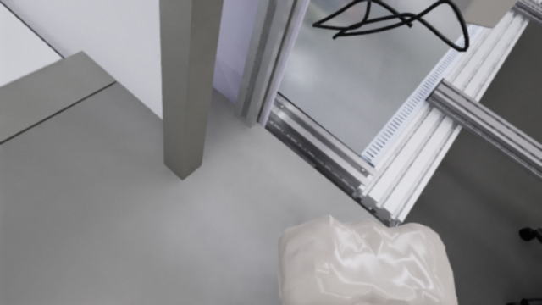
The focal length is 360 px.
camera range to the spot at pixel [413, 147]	68.6 centimeters
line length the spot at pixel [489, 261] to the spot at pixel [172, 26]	162.5 centimeters
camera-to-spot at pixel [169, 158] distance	51.1 centimeters
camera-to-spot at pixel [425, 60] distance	84.8 centimeters
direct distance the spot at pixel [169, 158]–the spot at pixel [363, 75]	45.8 centimeters
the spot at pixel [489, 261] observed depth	148.7 centimeters
